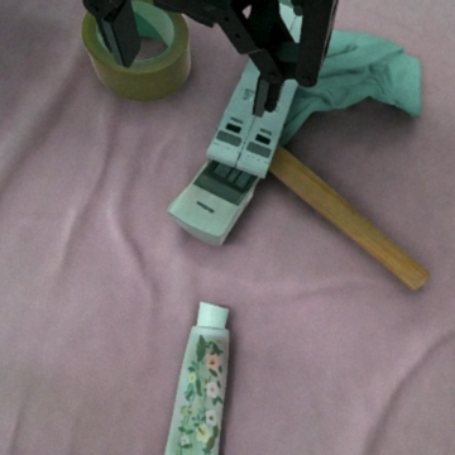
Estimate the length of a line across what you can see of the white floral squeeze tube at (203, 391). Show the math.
Actual span ~ 4.2 cm
Endpoints: (177, 389), (224, 394)
Apparent span = sqrt((224 - 177)**2 + (394 - 389)**2) = 47 px
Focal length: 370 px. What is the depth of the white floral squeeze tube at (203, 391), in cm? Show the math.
Distance from the camera = focal length * actual span / apparent span = 370 * 4.2 / 47 = 33.1 cm
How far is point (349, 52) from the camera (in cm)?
46.6
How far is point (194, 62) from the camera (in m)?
0.44
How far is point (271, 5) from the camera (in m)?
0.18
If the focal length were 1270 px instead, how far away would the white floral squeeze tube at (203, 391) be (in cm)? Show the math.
Distance from the camera = focal length * actual span / apparent span = 1270 * 4.2 / 47 = 113.5 cm
